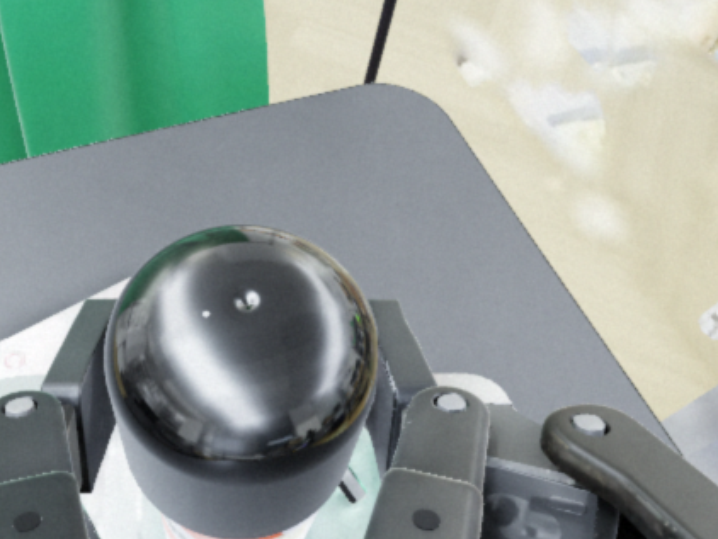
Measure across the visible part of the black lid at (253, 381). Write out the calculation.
Physical size ~ 4.7 cm
Edge pixels: (105, 381), (376, 381)
Apparent size = 376 - 105 = 271 px
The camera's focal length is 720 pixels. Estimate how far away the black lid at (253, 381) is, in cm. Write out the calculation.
Depth = focal length * physical size / apparent size = 720 * 4.7 / 271 = 12.5 cm
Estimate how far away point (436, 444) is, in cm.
9.8
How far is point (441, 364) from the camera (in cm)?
39.6
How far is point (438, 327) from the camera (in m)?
0.409
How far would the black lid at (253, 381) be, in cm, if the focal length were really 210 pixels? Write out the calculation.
Depth = focal length * physical size / apparent size = 210 * 4.7 / 271 = 3.6 cm
